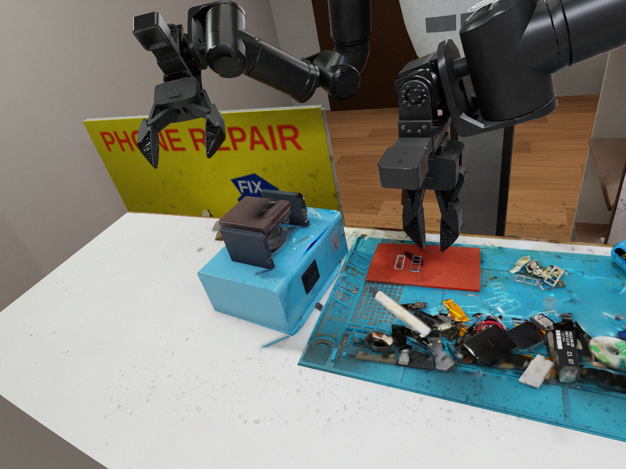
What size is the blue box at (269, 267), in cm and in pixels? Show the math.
Actual span ≈ 22.2 cm
Endpoints: (248, 321), (300, 193)
Apparent span = sqrt((300 - 248)^2 + (321 - 193)^2) = 138 px
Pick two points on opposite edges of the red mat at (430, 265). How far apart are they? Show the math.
Actual span ≈ 17.5 cm
Endpoints: (371, 260), (479, 270)
Apparent span = sqrt((479 - 371)^2 + (270 - 260)^2) = 108 px
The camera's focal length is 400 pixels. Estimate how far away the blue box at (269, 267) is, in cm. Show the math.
Depth = focal length * actual span / apparent span = 400 * 22.2 / 138 = 64.3 cm
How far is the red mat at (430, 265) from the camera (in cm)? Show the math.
Depth = focal length * actual span / apparent span = 400 * 17.5 / 108 = 64.8 cm
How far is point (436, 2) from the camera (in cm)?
64.7
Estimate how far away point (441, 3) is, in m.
0.645
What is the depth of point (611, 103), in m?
1.276
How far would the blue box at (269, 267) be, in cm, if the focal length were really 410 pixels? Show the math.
Depth = focal length * actual span / apparent span = 410 * 22.2 / 138 = 66.0 cm
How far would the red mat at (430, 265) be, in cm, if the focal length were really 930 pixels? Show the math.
Depth = focal length * actual span / apparent span = 930 * 17.5 / 108 = 150.7 cm
